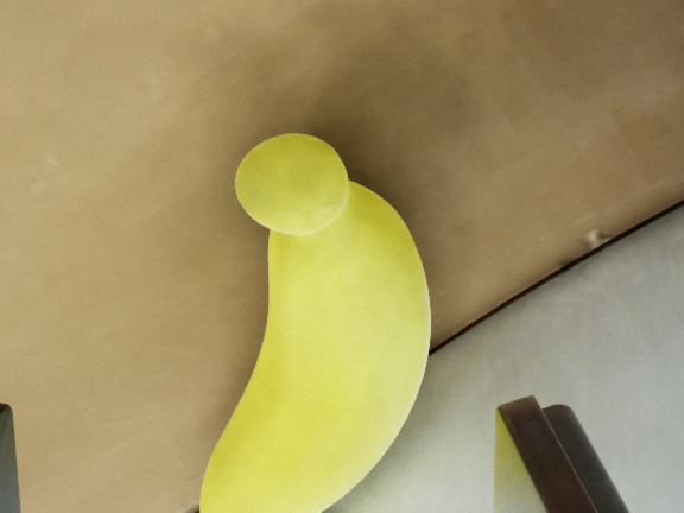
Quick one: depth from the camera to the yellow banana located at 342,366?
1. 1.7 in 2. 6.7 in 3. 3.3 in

2

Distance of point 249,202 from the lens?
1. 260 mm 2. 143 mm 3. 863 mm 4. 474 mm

2

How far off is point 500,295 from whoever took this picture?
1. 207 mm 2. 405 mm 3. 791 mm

1

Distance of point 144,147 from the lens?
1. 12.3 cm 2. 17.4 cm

2

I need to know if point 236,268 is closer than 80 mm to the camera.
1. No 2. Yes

1

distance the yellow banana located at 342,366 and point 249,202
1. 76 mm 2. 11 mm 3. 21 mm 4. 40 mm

4

